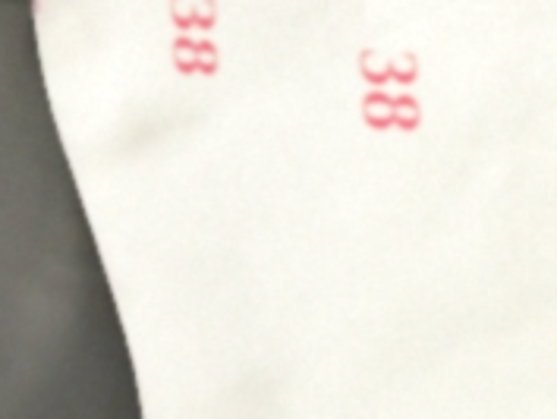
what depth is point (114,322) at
257 mm.
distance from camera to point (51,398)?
255 mm.
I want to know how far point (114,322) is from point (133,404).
12 mm.
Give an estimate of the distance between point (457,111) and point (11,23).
71 mm.
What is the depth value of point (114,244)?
248 mm.
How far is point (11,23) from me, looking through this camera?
268 mm.
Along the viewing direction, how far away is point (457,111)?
244 mm.
